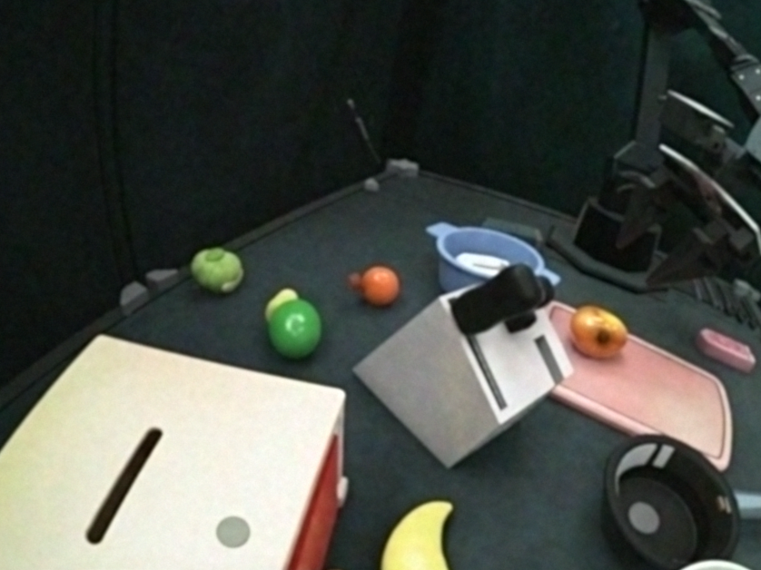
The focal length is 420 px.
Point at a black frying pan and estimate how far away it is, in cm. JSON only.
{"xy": [663, 516], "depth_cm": 25.1}
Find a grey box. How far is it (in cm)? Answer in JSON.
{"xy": [430, 366], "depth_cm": 24.7}
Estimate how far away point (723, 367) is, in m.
0.430
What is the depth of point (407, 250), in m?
0.509
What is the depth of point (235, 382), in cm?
18.1
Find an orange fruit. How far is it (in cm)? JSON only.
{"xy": [383, 285], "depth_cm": 38.2}
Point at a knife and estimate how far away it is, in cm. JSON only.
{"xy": [505, 293], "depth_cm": 18.6}
